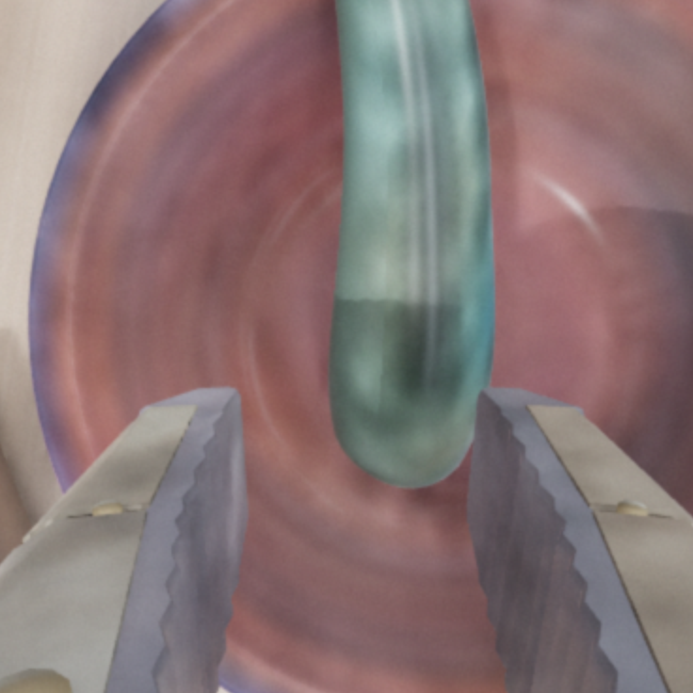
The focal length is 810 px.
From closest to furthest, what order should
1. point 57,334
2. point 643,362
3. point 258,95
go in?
point 57,334
point 258,95
point 643,362

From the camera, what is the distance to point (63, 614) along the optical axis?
66 mm

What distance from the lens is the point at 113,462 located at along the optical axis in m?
0.096

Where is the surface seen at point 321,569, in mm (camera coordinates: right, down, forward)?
(-6, 50, 181)

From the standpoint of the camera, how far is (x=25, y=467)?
8.42 inches

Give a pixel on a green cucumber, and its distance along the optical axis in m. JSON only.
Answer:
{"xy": [419, 55], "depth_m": 0.141}

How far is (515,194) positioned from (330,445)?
0.078 m

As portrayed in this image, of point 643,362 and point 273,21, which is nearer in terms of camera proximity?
point 273,21

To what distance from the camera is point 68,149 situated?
15.4 cm

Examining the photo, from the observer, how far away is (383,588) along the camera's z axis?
7.18 inches

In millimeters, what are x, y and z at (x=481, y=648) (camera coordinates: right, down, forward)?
(28, 62, 165)

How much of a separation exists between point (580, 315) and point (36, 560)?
0.158 metres

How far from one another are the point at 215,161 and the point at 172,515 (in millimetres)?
109

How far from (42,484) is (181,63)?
118mm

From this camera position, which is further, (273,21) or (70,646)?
(273,21)

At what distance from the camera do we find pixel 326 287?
8.09 inches

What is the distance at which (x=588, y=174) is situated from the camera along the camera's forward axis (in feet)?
0.651

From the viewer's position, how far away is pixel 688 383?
189 mm
